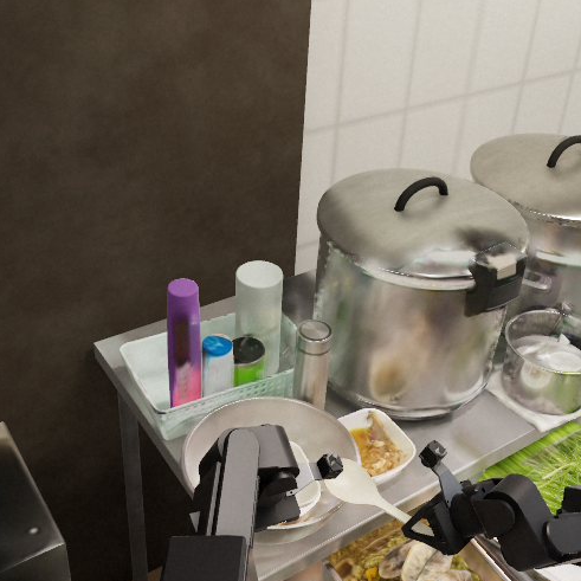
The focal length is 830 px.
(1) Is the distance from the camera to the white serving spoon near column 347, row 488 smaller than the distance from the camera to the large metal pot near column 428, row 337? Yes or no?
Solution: Yes
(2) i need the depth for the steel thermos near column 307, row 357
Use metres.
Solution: 1.46 m
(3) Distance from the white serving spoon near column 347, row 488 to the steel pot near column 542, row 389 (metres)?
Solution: 0.54 m
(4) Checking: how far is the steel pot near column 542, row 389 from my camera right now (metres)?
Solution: 1.61 m
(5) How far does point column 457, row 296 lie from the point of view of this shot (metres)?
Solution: 1.42 m
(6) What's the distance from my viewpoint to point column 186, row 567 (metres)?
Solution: 0.84 m
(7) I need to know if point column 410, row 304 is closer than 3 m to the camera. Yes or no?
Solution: Yes
